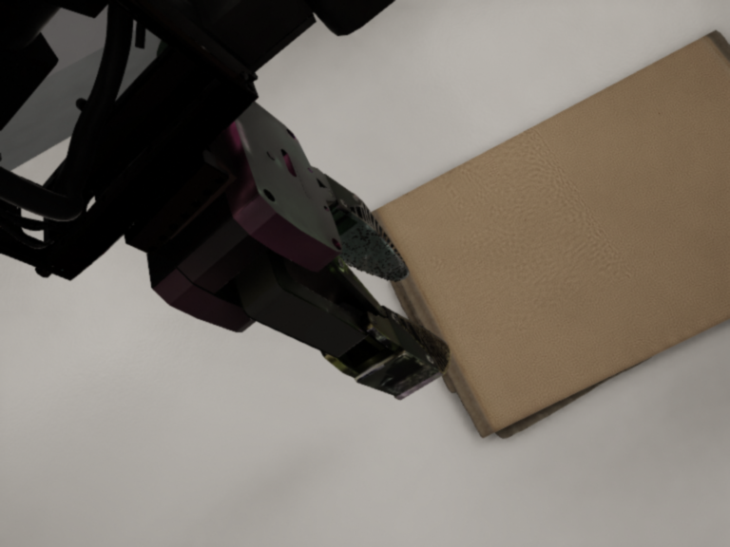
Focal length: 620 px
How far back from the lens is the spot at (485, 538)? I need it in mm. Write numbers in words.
Four hundred sixty-three millimetres.
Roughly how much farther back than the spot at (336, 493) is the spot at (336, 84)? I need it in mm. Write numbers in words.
Seventy-seven millimetres.
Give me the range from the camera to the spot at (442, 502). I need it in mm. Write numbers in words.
Four hundred seventy-two millimetres.
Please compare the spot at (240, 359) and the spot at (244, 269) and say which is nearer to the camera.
The spot at (244, 269).
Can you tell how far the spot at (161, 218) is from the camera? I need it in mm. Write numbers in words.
Two hundred eleven millimetres.
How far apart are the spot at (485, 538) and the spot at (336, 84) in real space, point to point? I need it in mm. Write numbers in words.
Three hundred ninety-six millimetres.
